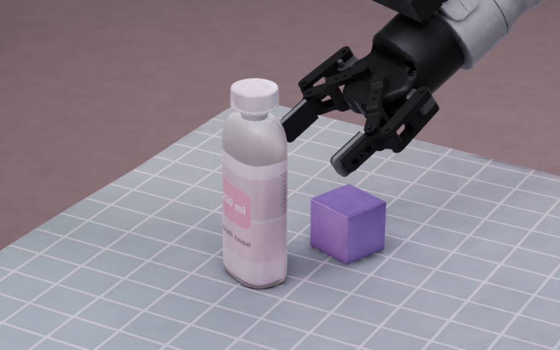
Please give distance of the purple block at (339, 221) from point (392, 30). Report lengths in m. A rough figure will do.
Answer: Around 0.2 m, point to point.
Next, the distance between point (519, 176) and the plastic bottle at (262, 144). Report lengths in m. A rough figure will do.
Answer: Roughly 0.4 m in a straight line.
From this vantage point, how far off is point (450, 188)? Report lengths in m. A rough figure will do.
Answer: Its depth is about 1.6 m.
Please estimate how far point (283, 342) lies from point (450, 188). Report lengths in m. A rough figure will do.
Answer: Around 0.3 m.
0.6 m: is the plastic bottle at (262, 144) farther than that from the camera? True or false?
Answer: true
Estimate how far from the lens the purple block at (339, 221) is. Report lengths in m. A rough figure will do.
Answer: Estimated at 1.4 m.
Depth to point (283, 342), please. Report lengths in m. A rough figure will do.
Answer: 1.3 m.
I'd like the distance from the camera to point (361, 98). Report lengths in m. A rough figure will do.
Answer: It's 1.4 m away.
